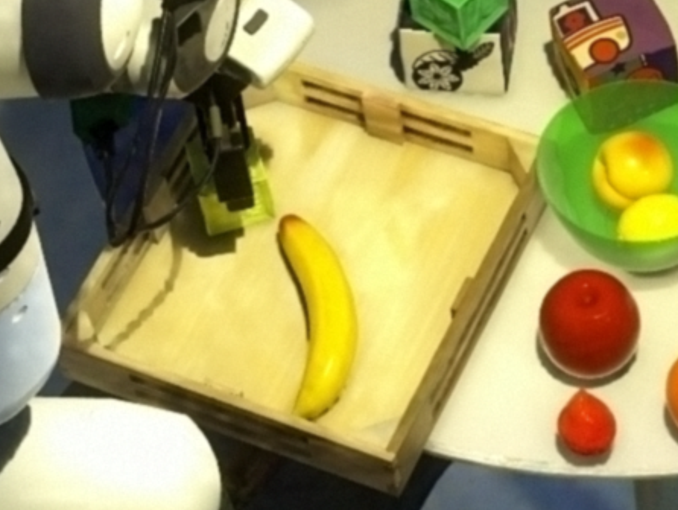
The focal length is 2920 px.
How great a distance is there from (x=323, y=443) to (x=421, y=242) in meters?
0.212

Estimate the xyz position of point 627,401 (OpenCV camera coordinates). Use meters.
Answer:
(0.210, 0.106, 2.128)

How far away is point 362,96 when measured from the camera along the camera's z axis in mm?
2248

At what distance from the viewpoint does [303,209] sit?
7.400 ft

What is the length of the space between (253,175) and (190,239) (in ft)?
0.255

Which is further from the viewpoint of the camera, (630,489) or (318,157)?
(630,489)

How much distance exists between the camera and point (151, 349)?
7.214ft

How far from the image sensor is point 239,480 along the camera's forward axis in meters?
2.240

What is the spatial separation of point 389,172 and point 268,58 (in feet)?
0.882

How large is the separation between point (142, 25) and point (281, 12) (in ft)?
0.529

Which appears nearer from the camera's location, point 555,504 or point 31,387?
point 31,387

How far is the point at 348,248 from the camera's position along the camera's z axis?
2.229 meters

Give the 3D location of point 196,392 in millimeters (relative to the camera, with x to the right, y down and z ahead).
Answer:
(-103, 99, 2114)

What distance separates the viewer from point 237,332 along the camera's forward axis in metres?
2.198

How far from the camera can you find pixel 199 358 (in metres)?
2.189

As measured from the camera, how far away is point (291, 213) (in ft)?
7.396

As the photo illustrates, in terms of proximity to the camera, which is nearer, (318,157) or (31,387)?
(31,387)
